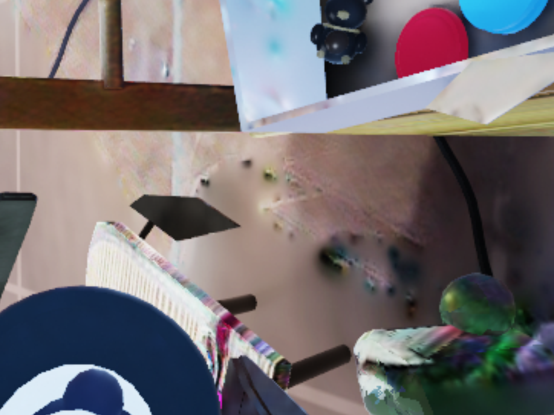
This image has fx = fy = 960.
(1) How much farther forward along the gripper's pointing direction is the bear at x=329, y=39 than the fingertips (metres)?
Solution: 0.353
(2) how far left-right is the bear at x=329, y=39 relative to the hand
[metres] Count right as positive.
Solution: +0.102
